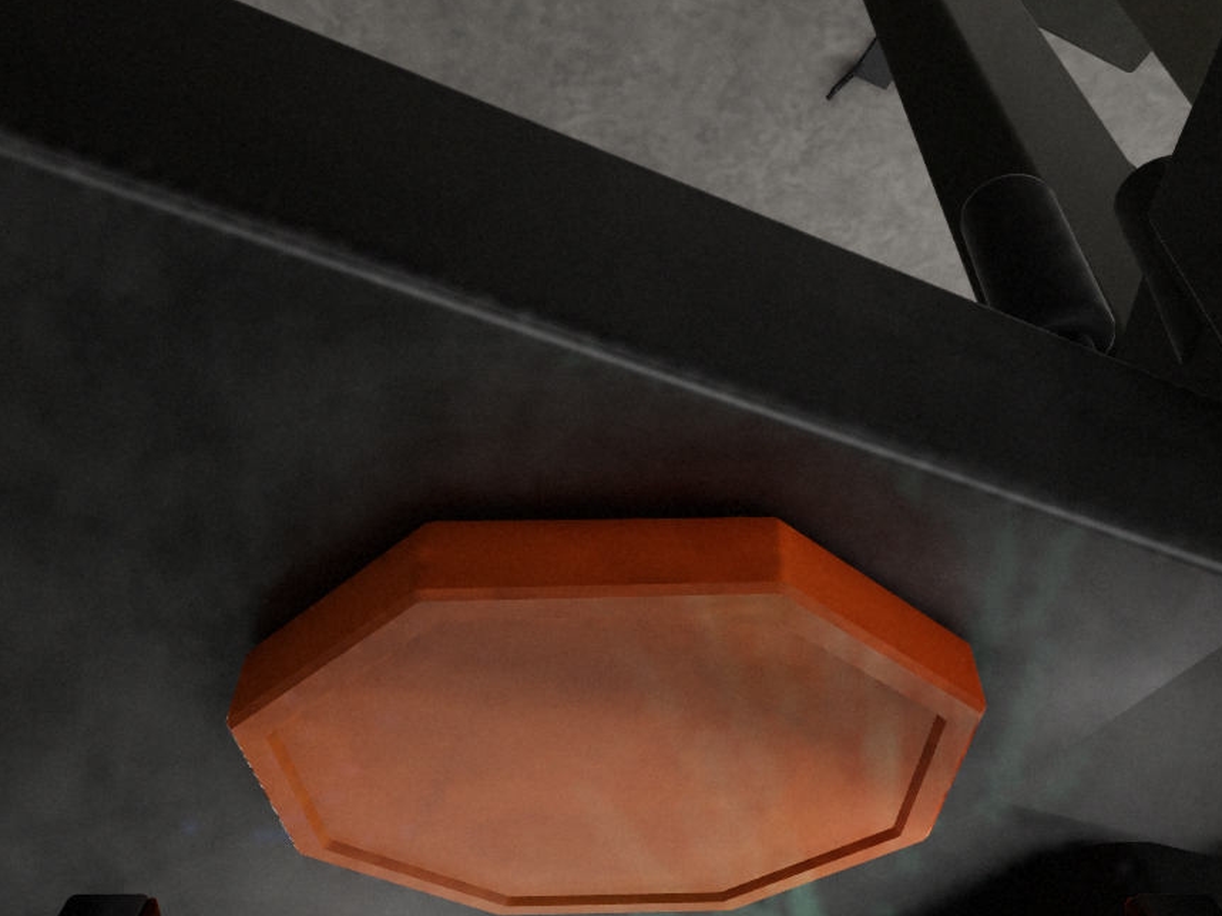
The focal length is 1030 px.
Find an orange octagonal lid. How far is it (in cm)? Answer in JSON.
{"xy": [708, 653], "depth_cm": 8.1}
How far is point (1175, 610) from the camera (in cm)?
9.0
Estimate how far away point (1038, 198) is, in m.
0.230
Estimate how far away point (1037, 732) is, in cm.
10.5
